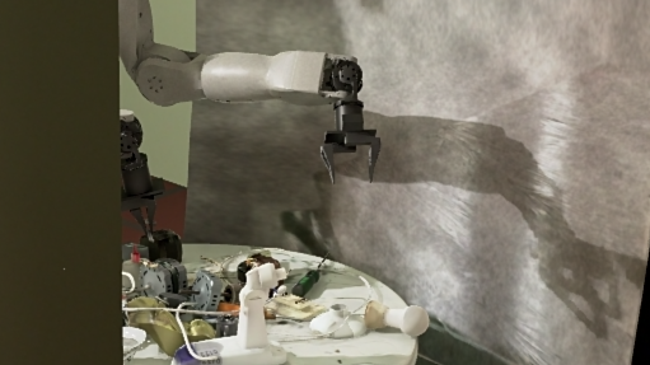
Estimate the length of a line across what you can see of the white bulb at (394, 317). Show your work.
Physical size ≈ 13.0 cm
Edge pixels: (363, 314), (428, 322)
Size in the image = √((428 - 363)² + (322 - 314)²) = 65 px
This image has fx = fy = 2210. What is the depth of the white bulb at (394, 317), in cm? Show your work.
Distance from the camera = focal length × physical size / size in the image = 2210 × 13.0 / 65 = 442.0 cm
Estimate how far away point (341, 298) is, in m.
4.515
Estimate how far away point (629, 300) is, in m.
4.669
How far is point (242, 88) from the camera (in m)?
4.569
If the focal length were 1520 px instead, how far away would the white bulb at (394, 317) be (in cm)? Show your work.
Distance from the camera = focal length × physical size / size in the image = 1520 × 13.0 / 65 = 304.0 cm
